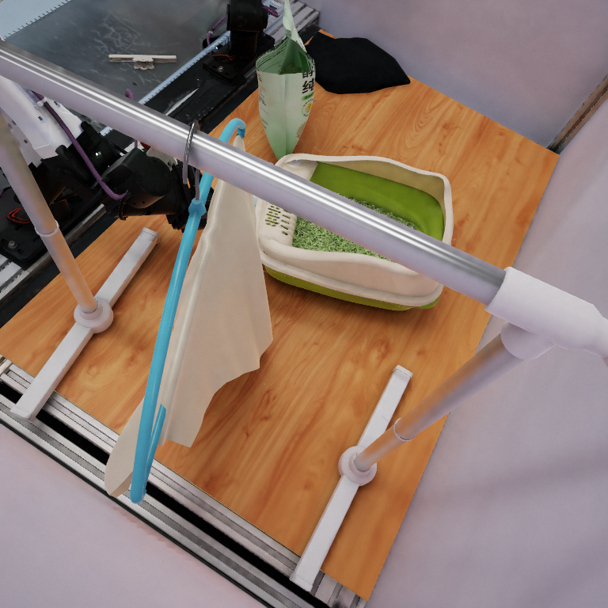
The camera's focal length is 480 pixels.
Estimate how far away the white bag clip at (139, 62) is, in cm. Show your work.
True size ≈ 12.5 cm
Edge pixels: (120, 62), (176, 62)
Apparent size = 176 − 120 = 56 px
Distance from the camera = focal length × true size ÷ apparent size = 480 × 12.5 ÷ 56 = 107.1 cm
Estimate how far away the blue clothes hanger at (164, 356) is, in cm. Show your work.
True size ≈ 25.0 cm
Edge pixels: (135, 504), (200, 180)
Apparent size = √((200 − 135)² + (504 − 180)²) = 330 px
Distance from the camera = focal length × true size ÷ apparent size = 480 × 25.0 ÷ 330 = 36.4 cm
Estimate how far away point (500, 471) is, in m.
0.54
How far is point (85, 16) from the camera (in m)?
1.16
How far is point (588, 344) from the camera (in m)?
0.28
